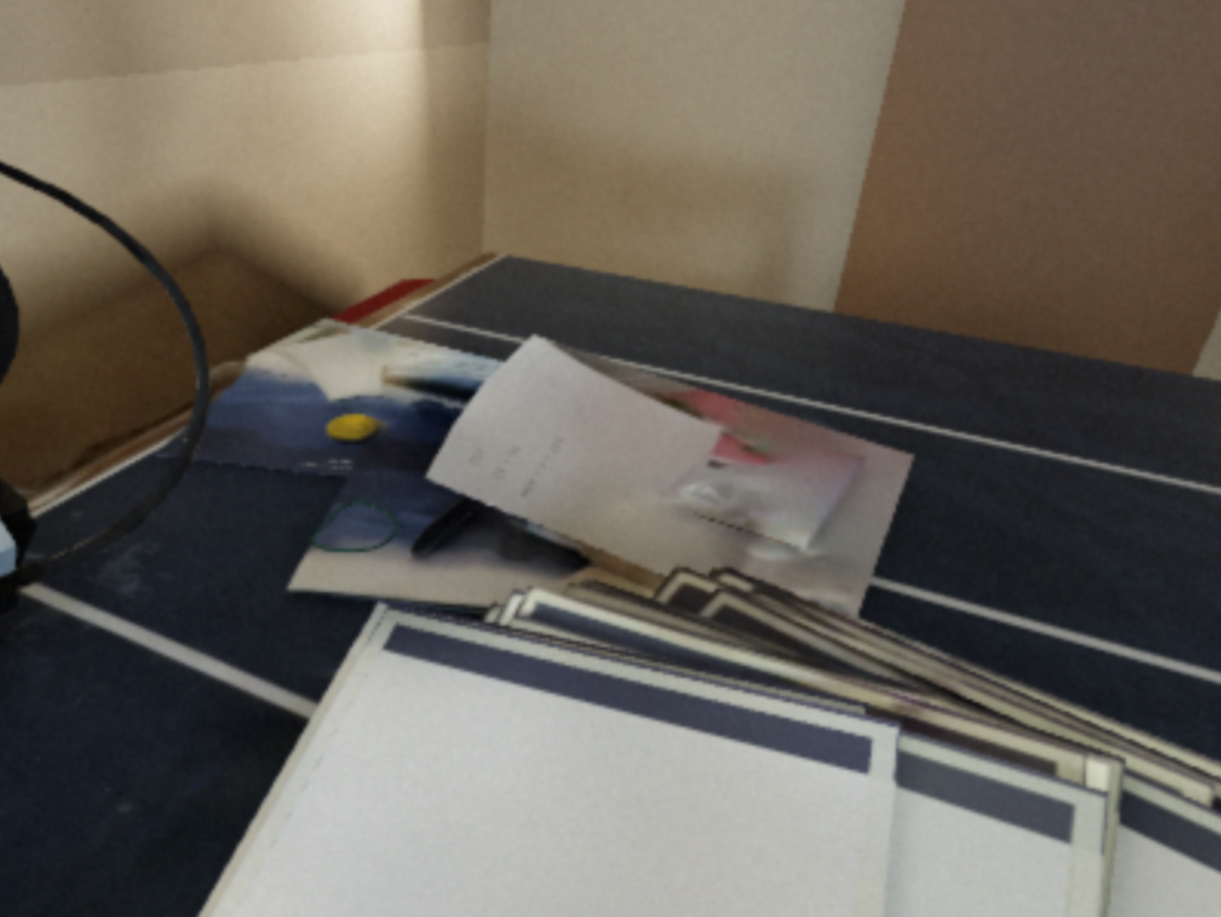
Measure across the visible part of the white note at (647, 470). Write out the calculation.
Actual span ≈ 22.8 cm
Endpoints: (463, 412), (883, 545)
Span in pixels = √((883 - 463)² + (545 - 412)²) = 441 px
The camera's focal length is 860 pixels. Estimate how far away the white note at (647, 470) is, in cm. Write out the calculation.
Depth = focal length · actual span / span in pixels = 860 · 22.8 / 441 = 44.5 cm
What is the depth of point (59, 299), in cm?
145.3
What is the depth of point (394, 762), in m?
0.231
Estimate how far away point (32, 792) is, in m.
0.316
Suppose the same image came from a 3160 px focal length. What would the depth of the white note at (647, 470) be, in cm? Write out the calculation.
Depth = focal length · actual span / span in pixels = 3160 · 22.8 / 441 = 163.4 cm
